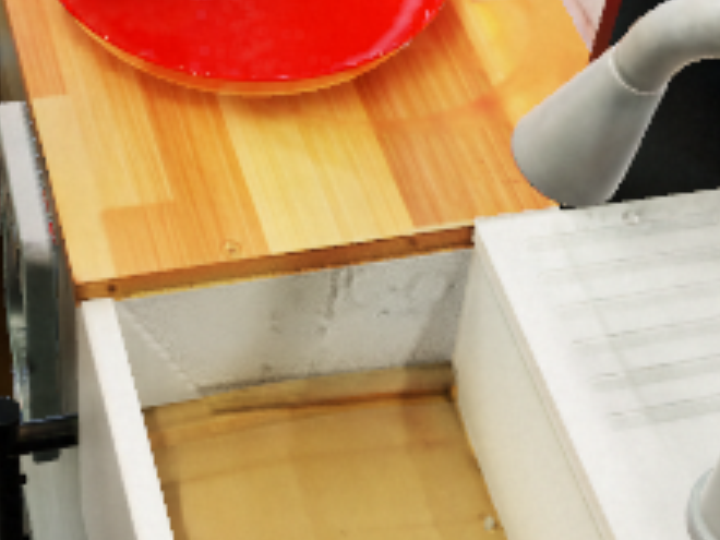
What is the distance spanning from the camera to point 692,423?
0.715 meters

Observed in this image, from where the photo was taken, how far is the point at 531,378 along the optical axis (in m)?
0.743

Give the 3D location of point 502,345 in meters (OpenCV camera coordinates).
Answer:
(0.057, 0.030, 0.772)

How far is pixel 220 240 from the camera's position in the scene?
0.758 meters

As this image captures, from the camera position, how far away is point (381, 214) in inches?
30.55

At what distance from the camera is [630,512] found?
68.5 cm

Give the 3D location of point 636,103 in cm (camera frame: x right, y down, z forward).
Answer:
(8.4, -5.0, 57.8)

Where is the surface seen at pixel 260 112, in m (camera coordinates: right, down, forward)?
(-0.042, -0.066, 0.810)

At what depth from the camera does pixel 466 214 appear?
780 millimetres

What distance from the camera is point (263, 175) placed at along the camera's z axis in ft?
2.576

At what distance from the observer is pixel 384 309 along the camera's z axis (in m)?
0.802

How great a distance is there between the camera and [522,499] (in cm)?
77.6
